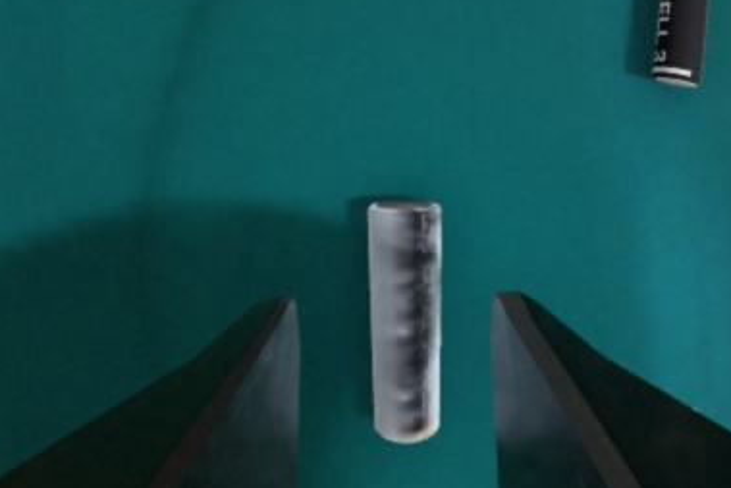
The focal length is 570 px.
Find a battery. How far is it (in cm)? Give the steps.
Pixel: (415, 261)
Edges: (370, 322), (439, 322)
Apparent size = 439 − 370 = 69 px
True size ≈ 1.4 cm
Distance = focal length × true size ÷ apparent size = 570 × 1.4 ÷ 69 = 11.6 cm
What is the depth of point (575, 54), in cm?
10.7
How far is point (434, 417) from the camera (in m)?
0.119
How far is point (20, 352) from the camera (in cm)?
9.3
